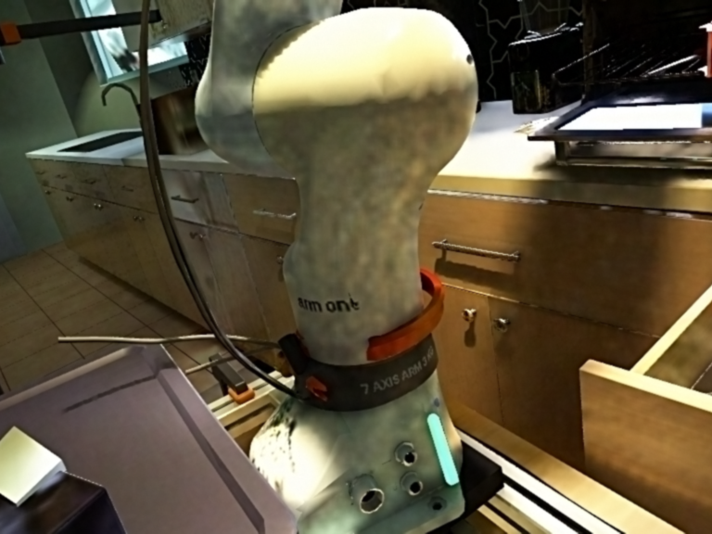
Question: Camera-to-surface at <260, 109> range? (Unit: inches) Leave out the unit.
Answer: 14.4

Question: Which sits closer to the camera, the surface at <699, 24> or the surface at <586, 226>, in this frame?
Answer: surface at <586, 226>

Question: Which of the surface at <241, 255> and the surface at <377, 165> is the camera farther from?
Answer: surface at <241, 255>

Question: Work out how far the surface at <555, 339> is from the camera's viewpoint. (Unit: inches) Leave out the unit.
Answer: 40.4

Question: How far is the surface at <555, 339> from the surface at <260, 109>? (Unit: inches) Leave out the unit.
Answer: 32.3

